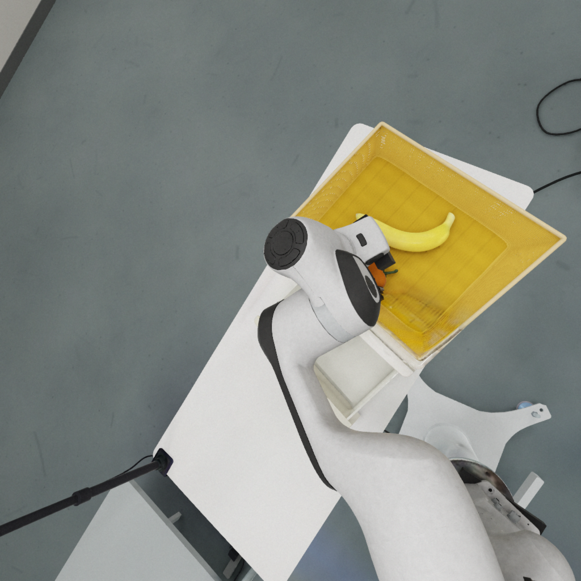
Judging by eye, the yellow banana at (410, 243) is 0.71 meters from the camera.
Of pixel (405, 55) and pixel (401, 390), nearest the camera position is pixel (401, 390).
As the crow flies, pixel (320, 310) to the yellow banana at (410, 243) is 0.36 meters.
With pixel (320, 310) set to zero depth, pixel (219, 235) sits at 1.78 meters.
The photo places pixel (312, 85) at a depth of 2.18 meters.
